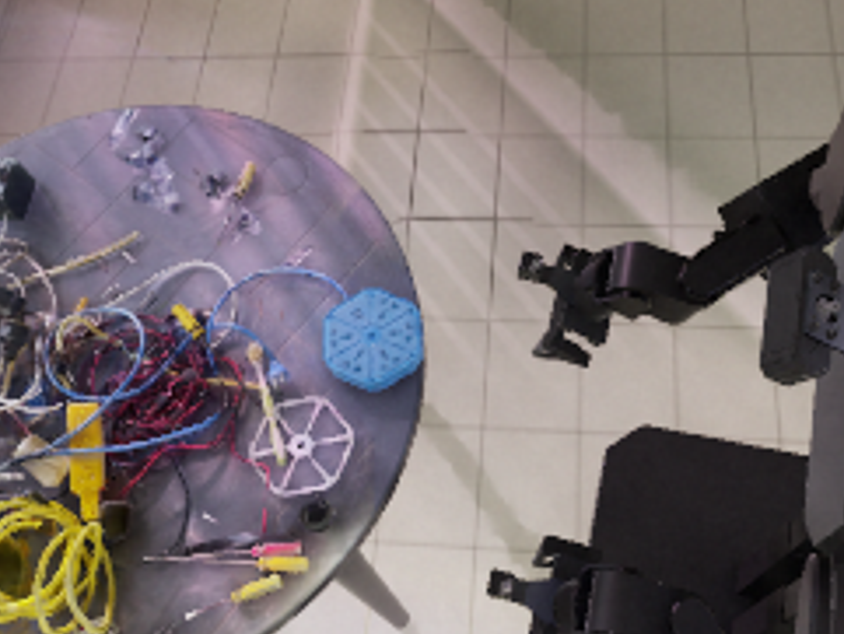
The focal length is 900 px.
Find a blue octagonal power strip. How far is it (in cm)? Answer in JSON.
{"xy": [386, 331], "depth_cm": 128.4}
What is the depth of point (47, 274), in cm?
141.4
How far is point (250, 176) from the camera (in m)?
1.446
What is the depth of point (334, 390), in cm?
128.8
